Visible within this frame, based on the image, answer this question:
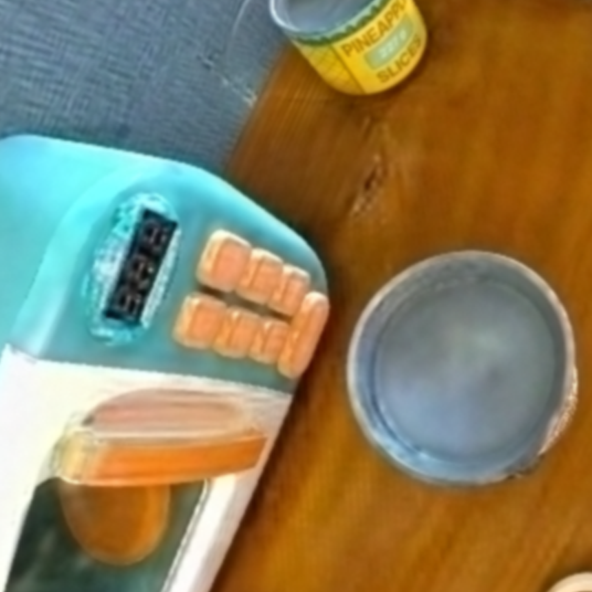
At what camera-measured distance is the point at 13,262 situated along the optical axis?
15.2cm

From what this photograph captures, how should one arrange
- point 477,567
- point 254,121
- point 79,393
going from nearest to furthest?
point 79,393, point 477,567, point 254,121

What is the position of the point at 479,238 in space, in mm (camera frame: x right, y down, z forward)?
(81, -26, 246)

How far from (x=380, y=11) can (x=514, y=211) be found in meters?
0.107

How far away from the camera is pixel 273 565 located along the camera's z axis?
25.5cm

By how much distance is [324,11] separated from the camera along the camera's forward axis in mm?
256

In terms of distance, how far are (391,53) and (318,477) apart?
20.4 cm

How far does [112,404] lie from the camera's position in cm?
17.1

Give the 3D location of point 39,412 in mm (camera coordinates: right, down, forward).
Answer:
(-70, 30, 145)

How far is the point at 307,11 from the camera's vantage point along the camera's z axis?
0.261 m

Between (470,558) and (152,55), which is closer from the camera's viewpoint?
(470,558)

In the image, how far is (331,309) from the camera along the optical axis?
10.69 inches

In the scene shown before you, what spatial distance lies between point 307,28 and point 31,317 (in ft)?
0.628

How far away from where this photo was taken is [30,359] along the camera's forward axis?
0.140 m

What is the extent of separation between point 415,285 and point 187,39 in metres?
0.183

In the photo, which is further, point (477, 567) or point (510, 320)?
point (477, 567)

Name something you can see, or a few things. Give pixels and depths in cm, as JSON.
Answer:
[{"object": "teal toy microwave", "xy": [136, 353], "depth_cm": 17.0}, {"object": "tomato sauce can", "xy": [457, 331], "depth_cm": 17.1}]

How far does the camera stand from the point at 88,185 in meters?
0.152
